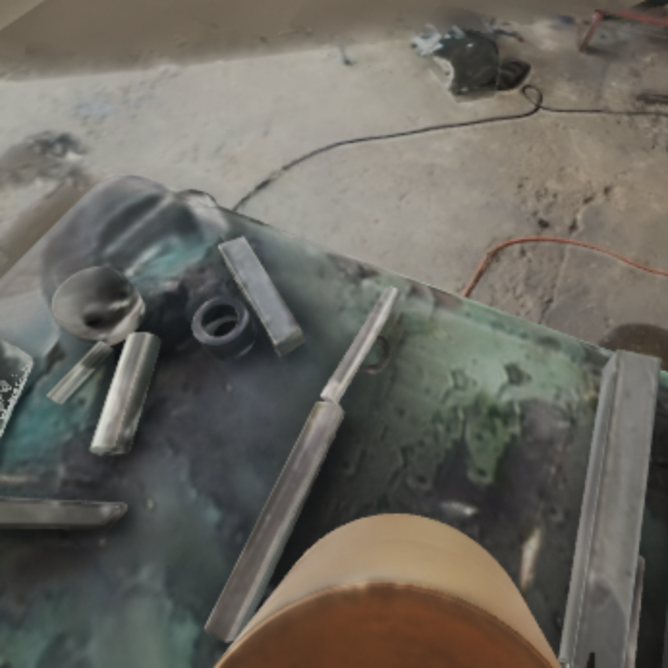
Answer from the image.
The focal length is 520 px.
From the camera's point of view, is the long grey metal bar at column 609, row 564 more than 9 inches away?
Nope.

Estimate depth: point column 336, row 620. [inches]
2.7 inches.

What is the distance between point column 421, row 574 and the long grey metal bar at column 609, row 564, measured point to point? [inches]
3.8 inches.

Let me know the depth of point column 365, row 587. [inches]
2.7 inches.

What's the z-distance of point column 93, row 506 from the camera? [inches]
7.1 inches.

In this image, which is closer: point column 302, row 445 or point column 421, row 574?
Point column 421, row 574.

In the actual world, point column 24, row 518 is how far from point column 93, row 506? [inches]
0.8 inches.

